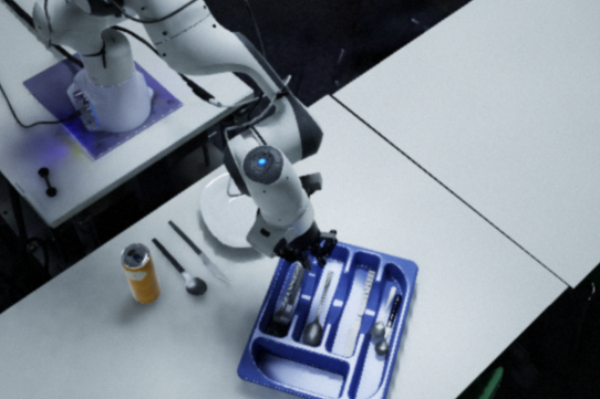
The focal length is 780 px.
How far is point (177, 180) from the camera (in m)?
2.356
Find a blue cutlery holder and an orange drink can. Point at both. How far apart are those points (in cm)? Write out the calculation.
Blue cutlery holder: pixel (310, 366), depth ≈ 152.9 cm
Orange drink can: pixel (137, 255), depth ≈ 151.8 cm
Offset across the image ≈ 39.9 cm
Depth offset = 152.9 - 151.8 = 1.1 cm
Distance = √(offset across the image² + depth offset²) = √(39.9² + 1.1²) = 39.9 cm
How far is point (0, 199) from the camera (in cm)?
231.0
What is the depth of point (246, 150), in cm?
132.7
